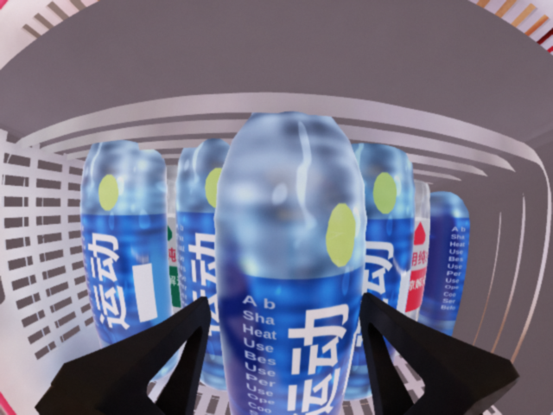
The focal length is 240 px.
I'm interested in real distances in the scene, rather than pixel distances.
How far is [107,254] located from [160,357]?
0.308ft

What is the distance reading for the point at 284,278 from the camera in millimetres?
76

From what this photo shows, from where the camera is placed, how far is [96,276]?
4.75 inches

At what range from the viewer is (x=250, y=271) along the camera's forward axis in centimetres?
7.9

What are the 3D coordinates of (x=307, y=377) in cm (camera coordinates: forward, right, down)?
(7.8, 1.2, 6.7)

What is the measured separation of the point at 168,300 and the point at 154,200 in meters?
0.08

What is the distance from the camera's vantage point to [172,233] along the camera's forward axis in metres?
0.18

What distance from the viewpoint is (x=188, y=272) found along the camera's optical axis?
0.439 feet

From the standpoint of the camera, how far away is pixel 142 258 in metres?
0.14

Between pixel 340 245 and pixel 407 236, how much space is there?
68 mm

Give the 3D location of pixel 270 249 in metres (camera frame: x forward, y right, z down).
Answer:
(0.077, -0.002, 0.014)

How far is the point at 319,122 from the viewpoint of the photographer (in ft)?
0.28

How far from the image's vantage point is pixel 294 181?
7.6cm

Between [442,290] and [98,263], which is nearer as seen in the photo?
[98,263]

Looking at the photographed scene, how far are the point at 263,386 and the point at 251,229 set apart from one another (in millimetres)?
66

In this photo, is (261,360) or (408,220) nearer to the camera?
(261,360)

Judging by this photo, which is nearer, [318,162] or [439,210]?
[318,162]

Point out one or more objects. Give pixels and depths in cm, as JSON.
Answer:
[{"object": "blue drink bottle", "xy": [277, 277], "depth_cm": 7.6}, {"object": "full white basket", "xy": [79, 341], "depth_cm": 13.9}]
